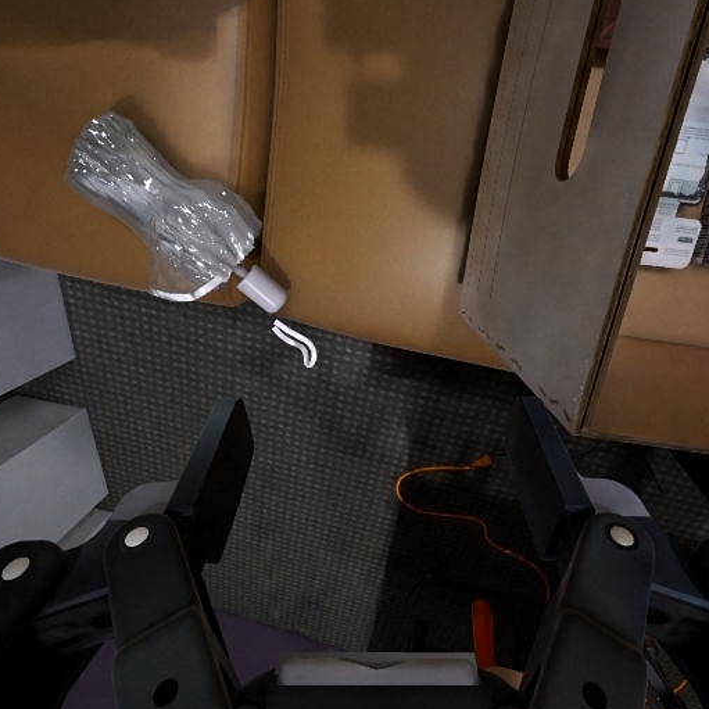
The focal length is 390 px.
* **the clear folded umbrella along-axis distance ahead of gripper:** 320 millimetres
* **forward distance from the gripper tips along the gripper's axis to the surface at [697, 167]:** 285 millimetres
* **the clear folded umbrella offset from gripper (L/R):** Left 217 millimetres
